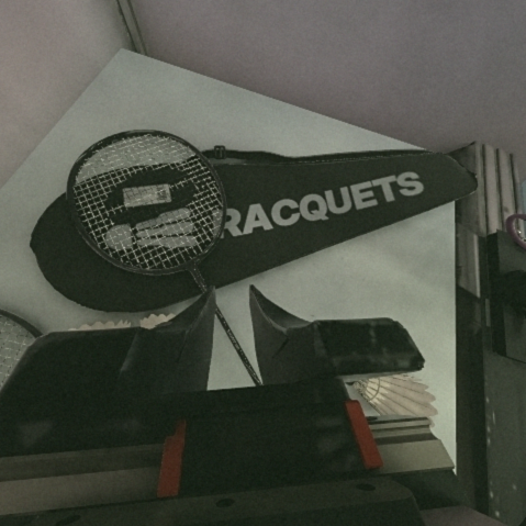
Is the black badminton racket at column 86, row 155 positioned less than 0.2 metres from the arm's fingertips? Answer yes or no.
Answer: No.
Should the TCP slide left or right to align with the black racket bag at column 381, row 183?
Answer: Right.
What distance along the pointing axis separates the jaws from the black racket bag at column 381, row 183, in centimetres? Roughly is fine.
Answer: 20 centimetres.
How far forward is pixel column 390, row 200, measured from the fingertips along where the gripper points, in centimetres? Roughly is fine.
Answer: 17 centimetres.
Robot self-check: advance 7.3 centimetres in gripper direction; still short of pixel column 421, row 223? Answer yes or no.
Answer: Yes.
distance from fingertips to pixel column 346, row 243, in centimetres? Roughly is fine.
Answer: 22 centimetres.
